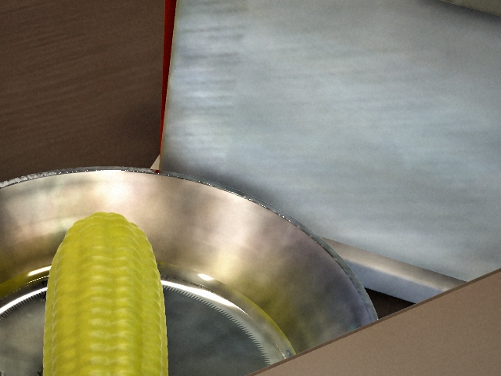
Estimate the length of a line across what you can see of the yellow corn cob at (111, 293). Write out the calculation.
Real size ~ 3.2 cm
Opposite edges: (46, 293), (162, 293)
Size in pixels = 162 - 46 = 116 px
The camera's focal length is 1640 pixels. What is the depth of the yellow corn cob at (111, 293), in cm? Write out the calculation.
Depth = focal length * real size / size in pixels = 1640 * 3.2 / 116 = 45.2 cm
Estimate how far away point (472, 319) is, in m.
0.294
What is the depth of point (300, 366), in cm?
27.9
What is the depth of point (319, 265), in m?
0.470
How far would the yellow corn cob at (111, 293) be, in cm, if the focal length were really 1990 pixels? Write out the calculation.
Depth = focal length * real size / size in pixels = 1990 * 3.2 / 116 = 54.9 cm
